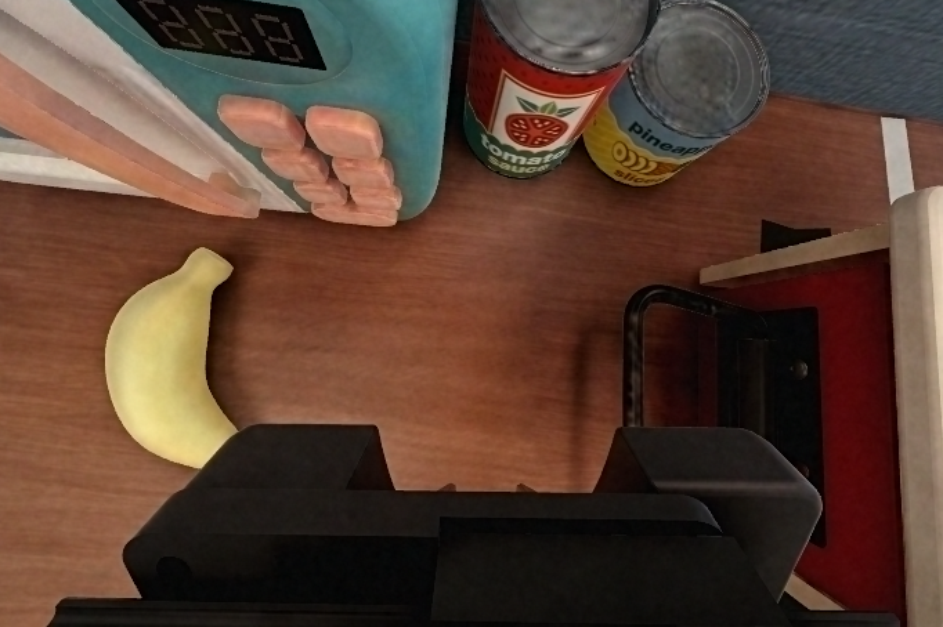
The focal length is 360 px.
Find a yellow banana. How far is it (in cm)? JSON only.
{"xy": [159, 405], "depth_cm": 14.4}
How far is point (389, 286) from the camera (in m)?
0.184
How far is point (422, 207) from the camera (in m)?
0.157
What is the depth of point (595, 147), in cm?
19.2
